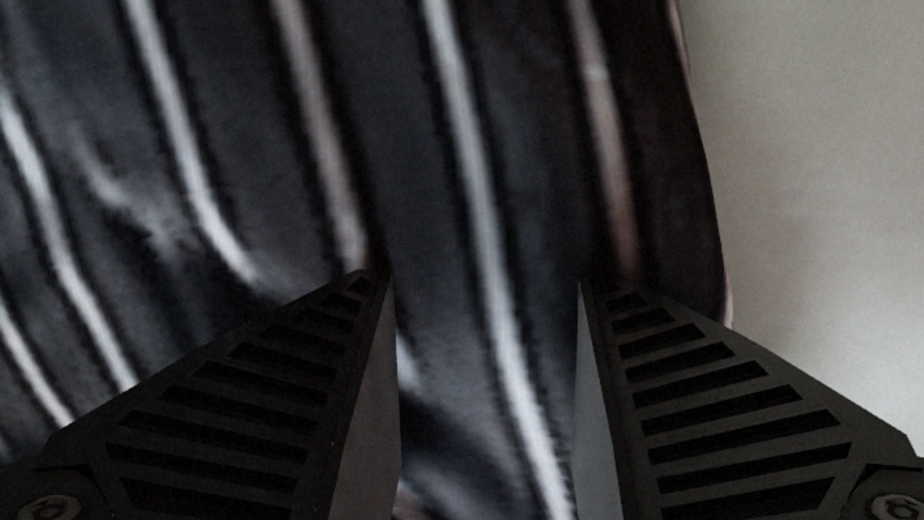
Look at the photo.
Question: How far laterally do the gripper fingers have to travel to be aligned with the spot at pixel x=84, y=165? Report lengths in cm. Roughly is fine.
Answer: Left 5 cm.

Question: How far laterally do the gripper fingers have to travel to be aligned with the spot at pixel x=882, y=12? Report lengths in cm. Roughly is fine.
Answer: Right 6 cm.

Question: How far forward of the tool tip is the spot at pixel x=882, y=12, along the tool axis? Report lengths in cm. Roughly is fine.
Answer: 4 cm.

